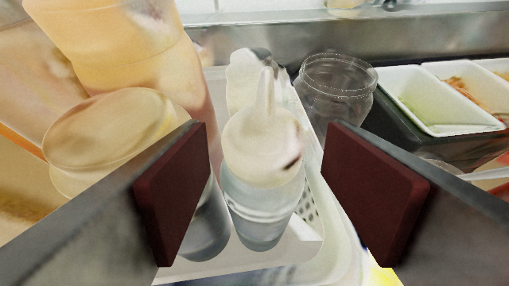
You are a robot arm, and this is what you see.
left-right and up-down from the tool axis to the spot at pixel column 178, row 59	Left by 5 centimetres, then up by 4 centimetres
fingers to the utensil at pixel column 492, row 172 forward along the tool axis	8 centimetres
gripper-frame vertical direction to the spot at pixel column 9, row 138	Down
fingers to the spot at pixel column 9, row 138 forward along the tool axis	7 centimetres
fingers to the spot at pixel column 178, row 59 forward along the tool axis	5 centimetres
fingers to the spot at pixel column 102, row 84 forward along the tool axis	3 centimetres
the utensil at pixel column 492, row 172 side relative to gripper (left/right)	Right
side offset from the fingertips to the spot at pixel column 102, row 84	Left by 8 centimetres
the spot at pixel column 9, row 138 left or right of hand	Left
